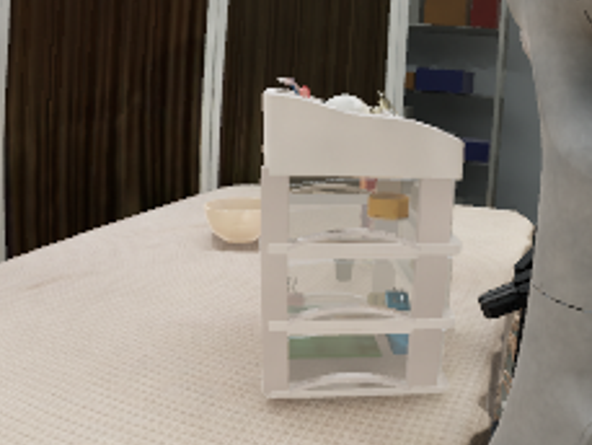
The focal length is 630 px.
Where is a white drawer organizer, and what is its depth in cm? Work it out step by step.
Pixel: (337, 303)
Endpoints: (259, 243), (462, 243)
Span in pixels = 462 - 259 = 203 px
Actual span ≈ 15.6 cm
Depth = focal length × actual span / span in pixels = 630 × 15.6 / 203 = 48.4 cm
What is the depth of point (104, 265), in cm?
81.2
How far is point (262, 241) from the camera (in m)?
0.456
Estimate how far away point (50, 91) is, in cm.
121.6
